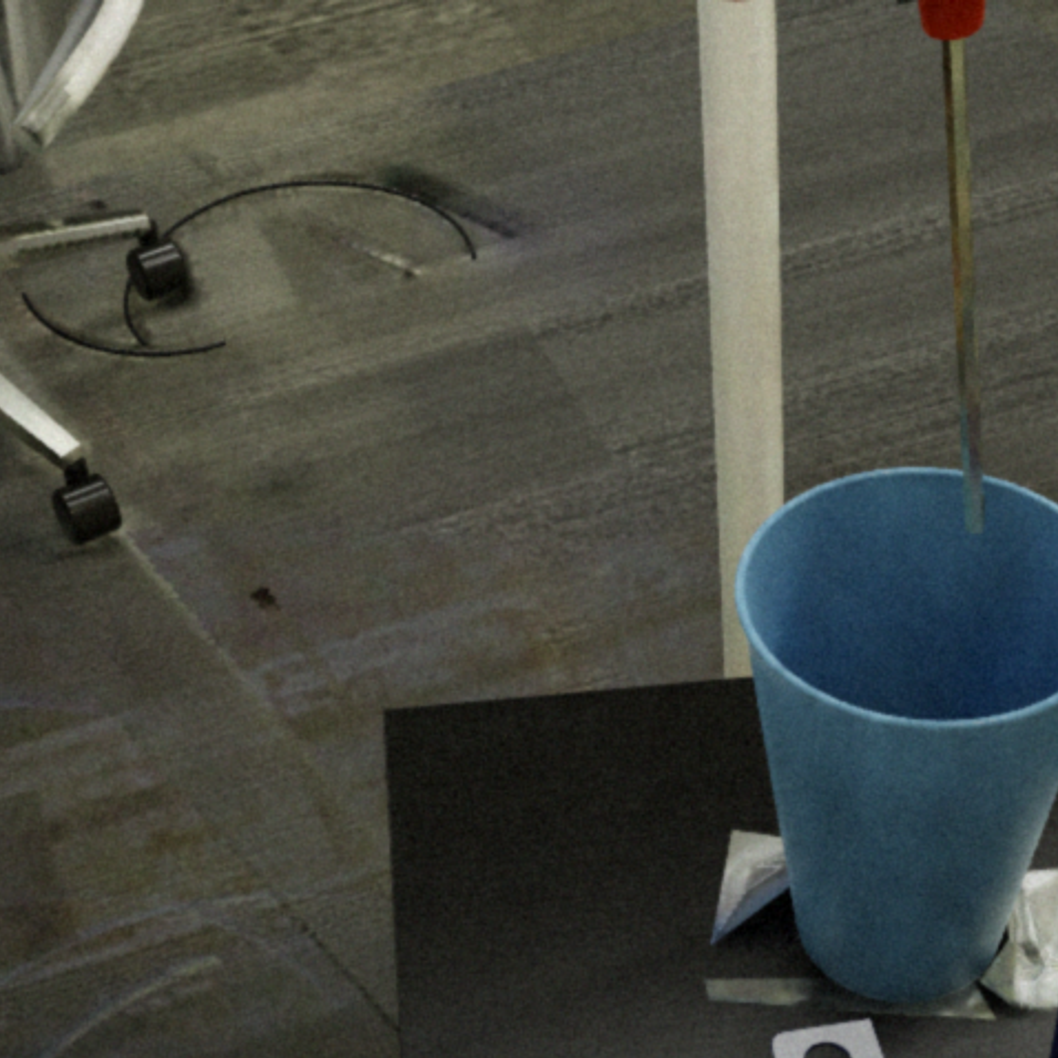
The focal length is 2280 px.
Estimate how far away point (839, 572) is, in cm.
59.1
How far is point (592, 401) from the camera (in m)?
2.34
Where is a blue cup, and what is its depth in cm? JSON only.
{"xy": [919, 696], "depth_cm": 61.9}
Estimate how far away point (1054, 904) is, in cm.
63.9
